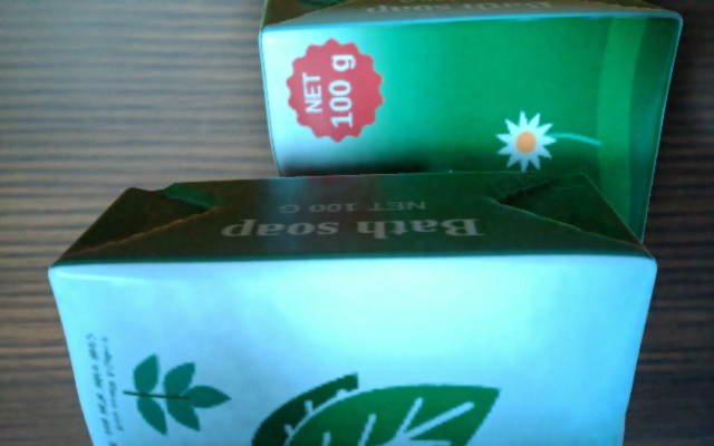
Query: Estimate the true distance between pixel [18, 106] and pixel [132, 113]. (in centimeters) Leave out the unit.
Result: 1.9
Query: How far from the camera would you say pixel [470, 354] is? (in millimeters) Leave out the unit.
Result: 67
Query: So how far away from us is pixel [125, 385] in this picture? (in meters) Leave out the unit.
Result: 0.069
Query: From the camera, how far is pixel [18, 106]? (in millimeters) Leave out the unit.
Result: 127
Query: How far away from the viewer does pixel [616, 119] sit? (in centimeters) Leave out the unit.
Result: 9.9
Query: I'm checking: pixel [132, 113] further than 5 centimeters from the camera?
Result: yes
